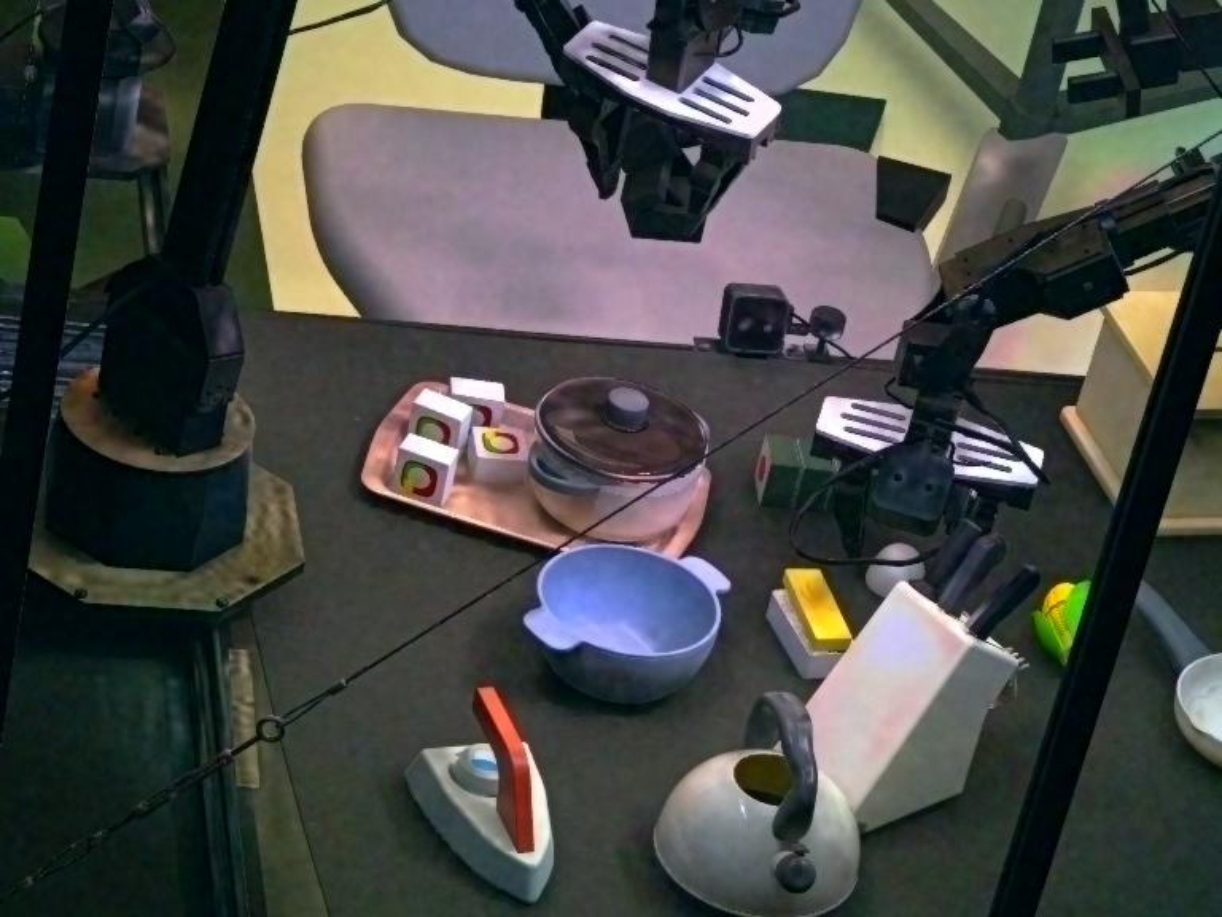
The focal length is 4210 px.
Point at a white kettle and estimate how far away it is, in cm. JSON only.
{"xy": [748, 852], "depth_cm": 250.6}
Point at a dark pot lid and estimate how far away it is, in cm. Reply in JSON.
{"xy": [607, 446], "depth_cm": 280.5}
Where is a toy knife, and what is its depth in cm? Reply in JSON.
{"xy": [988, 613], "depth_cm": 258.3}
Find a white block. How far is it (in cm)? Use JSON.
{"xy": [500, 456], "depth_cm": 285.6}
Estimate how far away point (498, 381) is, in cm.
297.8
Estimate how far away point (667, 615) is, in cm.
275.1
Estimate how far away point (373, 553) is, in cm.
277.7
